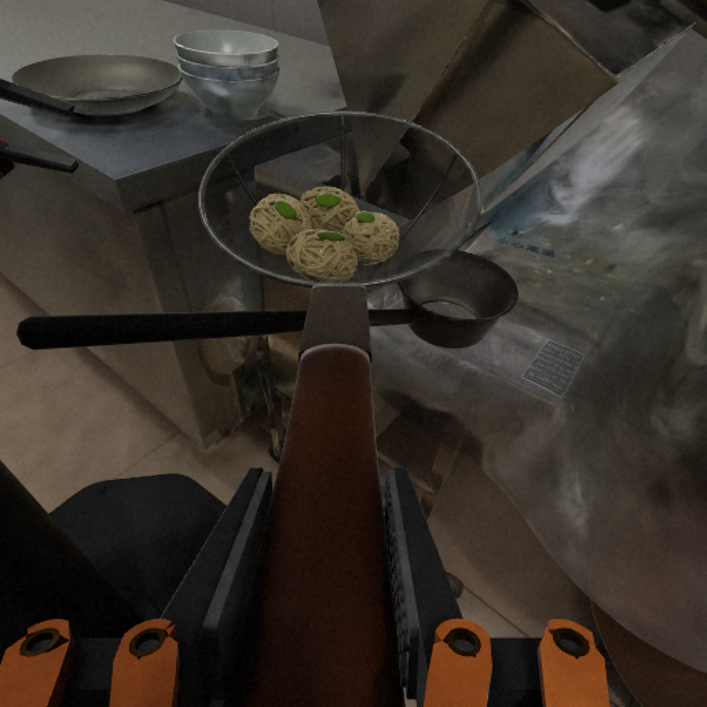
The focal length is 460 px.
point-to-point distance the spot at (560, 96)–the long handled ladle located at (469, 271):
241 mm.
point-to-point distance the white bowl located at (213, 54)–the metal noodle machine located at (403, 8):
357 mm.
point-to-point distance the spot at (295, 231)–the spot at (102, 270):
675 mm.
point-to-point distance the spot at (202, 601)–the spot at (297, 233):
327 mm.
point-to-point distance the spot at (46, 109)–the spot at (94, 120):
361 mm.
the white bowl located at (213, 54) z-depth:
717 mm.
proximity winner the metal noodle machine located at (403, 8) vs the long handled ladle located at (469, 271):
The metal noodle machine.
sensor-to-spot at (295, 231) distance:
382 mm.
